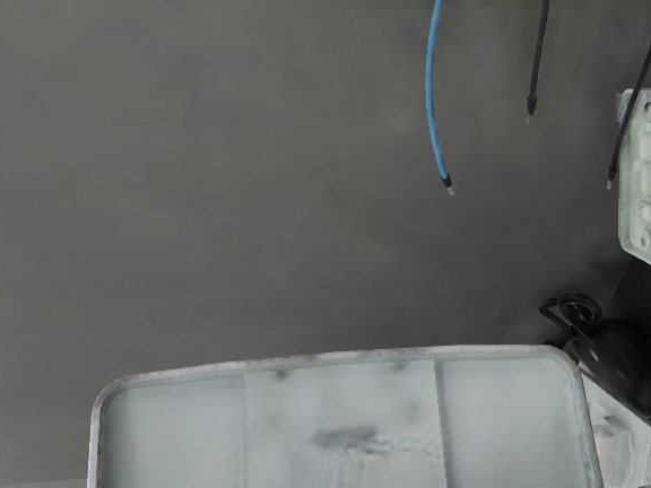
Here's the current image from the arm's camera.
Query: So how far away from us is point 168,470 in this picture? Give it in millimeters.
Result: 130 mm.
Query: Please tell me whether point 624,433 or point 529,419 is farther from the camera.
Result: Point 624,433.
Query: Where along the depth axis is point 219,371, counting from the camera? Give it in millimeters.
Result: 132 mm.
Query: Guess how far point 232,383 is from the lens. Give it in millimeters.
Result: 135 mm.
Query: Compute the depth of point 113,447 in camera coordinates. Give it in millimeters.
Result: 130 mm.
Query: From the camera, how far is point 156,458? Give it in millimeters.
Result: 131 mm.
